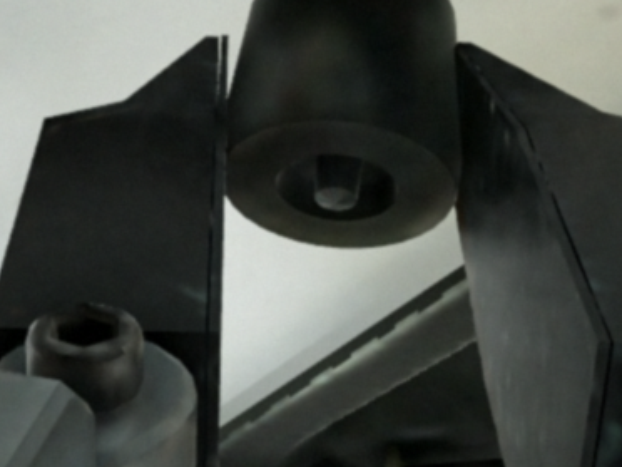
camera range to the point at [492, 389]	10.8 cm
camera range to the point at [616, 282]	8.3 cm
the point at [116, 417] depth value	6.8 cm
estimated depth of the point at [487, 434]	31.5 cm
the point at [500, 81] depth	11.6 cm
